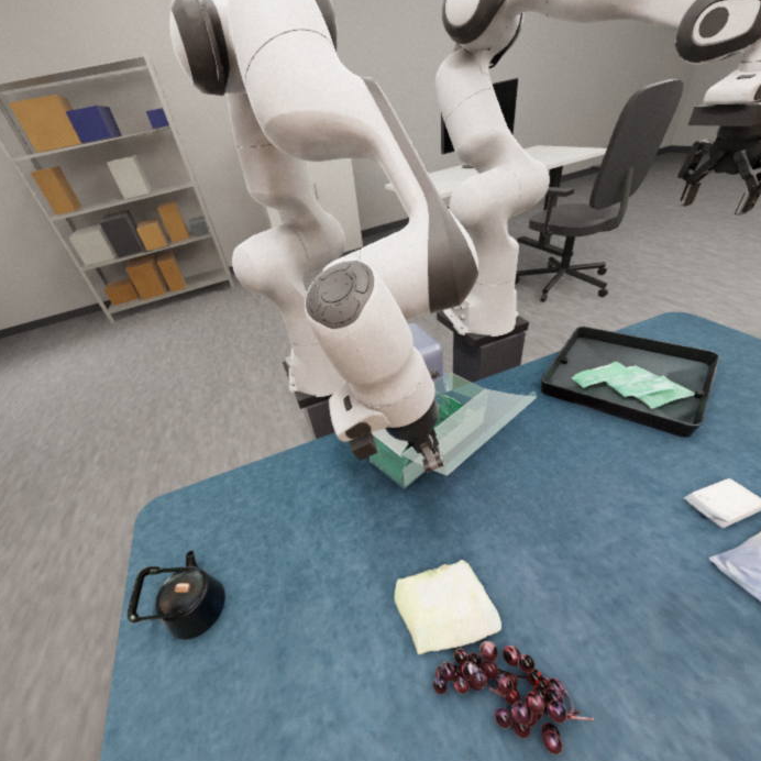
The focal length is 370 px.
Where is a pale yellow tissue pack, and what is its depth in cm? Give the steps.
Pixel: (461, 605)
Edge pixels: (404, 621), (486, 594)
Apparent size = √((486 - 404)² + (621 - 594)²) = 86 px
Real size ≈ 12.0 cm
Depth = focal length × real size / apparent size = 370 × 12.0 / 86 = 51.6 cm
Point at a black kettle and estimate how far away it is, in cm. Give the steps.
Pixel: (176, 624)
Edge pixels: (136, 578), (223, 607)
Apparent size = √((223 - 136)² + (607 - 578)²) = 92 px
Real size ≈ 13.5 cm
Depth = focal length × real size / apparent size = 370 × 13.5 / 92 = 54.3 cm
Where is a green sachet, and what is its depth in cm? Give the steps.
Pixel: (582, 379)
Edge pixels: (576, 381), (626, 367)
Apparent size = √((626 - 576)² + (381 - 367)²) = 52 px
Real size ≈ 11.6 cm
Depth = focal length × real size / apparent size = 370 × 11.6 / 52 = 82.5 cm
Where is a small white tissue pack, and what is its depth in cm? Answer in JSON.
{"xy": [727, 494], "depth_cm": 56.3}
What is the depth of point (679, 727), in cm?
39.9
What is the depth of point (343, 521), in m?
0.66
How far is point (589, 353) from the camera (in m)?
0.90
